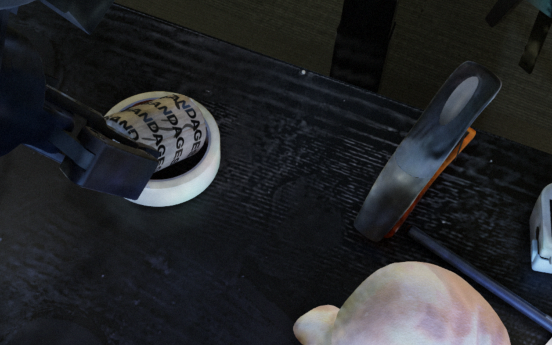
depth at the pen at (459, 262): 60.2 cm
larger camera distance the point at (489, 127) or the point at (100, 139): the point at (489, 127)
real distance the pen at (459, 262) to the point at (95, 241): 26.3 cm
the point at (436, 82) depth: 168.8 cm
